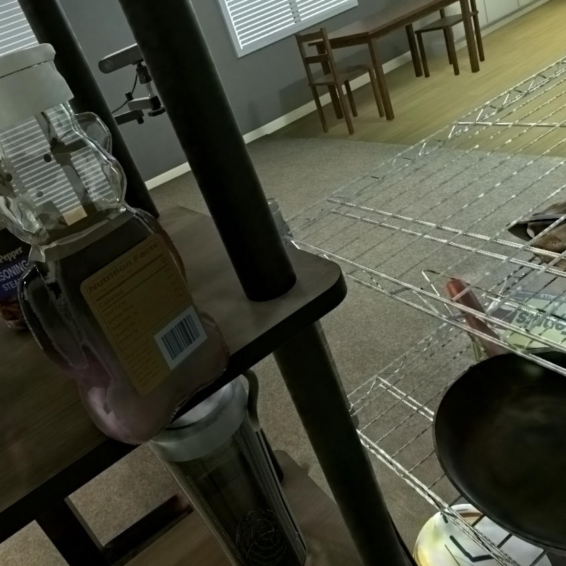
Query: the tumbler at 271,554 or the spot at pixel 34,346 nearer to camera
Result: spot at pixel 34,346
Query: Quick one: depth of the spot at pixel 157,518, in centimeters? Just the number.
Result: 145.4
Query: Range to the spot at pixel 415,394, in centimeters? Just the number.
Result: 161.6
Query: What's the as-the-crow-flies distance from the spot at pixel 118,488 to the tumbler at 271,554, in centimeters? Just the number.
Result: 135.6
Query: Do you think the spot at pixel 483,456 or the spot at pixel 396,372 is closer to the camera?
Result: spot at pixel 483,456
